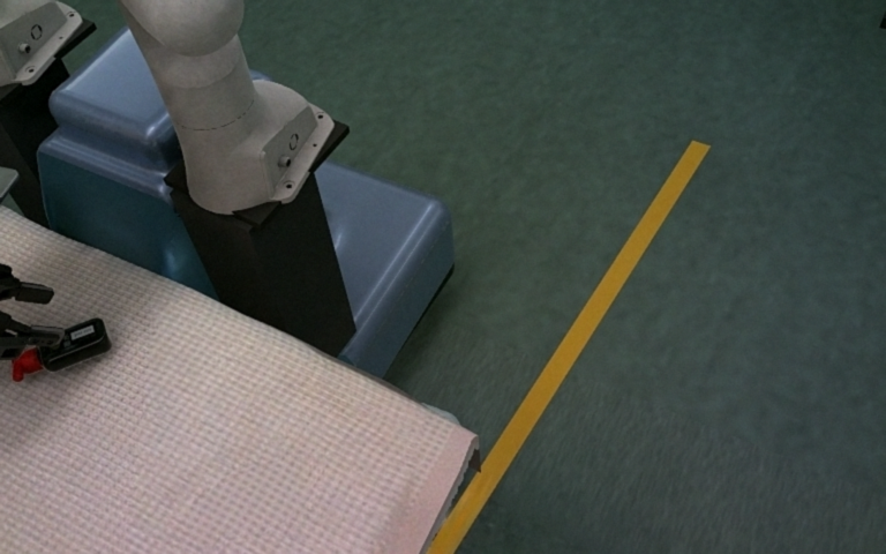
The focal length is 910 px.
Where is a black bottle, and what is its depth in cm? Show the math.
Position in the image: (75, 352)
Edge pixels: (67, 327), (80, 362)
Apparent span = sqrt((80 - 67)**2 + (362 - 327)**2) = 37 px
Real span ~ 4.6 cm
Distance = focal length * real span / apparent span = 910 * 4.6 / 37 = 113.1 cm
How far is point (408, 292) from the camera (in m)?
1.723
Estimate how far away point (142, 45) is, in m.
1.040
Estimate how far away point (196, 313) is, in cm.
111.7
